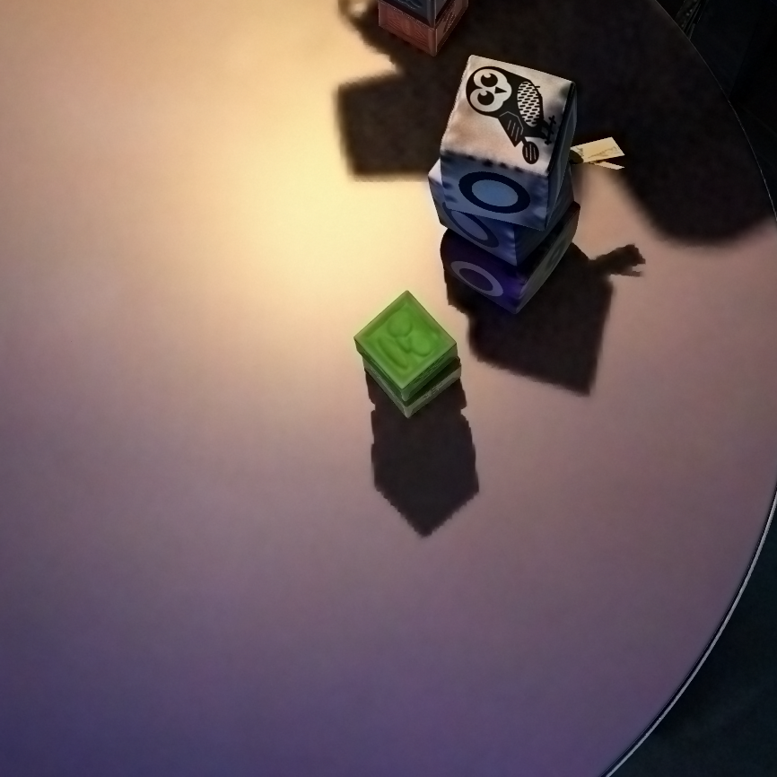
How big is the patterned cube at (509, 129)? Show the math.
Physical size: about 11.4 cm
Edges: (488, 216), (524, 67)
Size in pixels = sqrt((524 - 488)^2 + (216 - 67)^2) = 153 px
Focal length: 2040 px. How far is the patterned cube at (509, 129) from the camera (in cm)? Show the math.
Distance from the camera = focal length * physical size / size in pixels = 2040 * 11.4 / 153 = 152.0 cm
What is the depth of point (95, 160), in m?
1.667
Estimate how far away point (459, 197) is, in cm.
147.9
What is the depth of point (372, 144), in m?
1.675
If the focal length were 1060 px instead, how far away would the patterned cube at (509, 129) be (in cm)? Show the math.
Distance from the camera = focal length * physical size / size in pixels = 1060 * 11.4 / 153 = 79.0 cm
